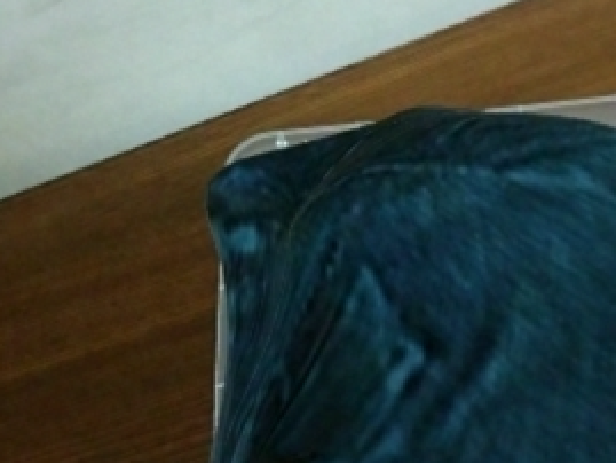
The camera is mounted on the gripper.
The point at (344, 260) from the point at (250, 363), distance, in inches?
roughly 0.9 in
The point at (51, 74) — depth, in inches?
roughly 22.6 in
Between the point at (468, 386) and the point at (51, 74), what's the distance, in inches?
roughly 20.4 in
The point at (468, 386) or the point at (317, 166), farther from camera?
the point at (317, 166)
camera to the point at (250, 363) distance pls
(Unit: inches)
roughly 5.0 in
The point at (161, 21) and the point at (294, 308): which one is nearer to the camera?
the point at (294, 308)
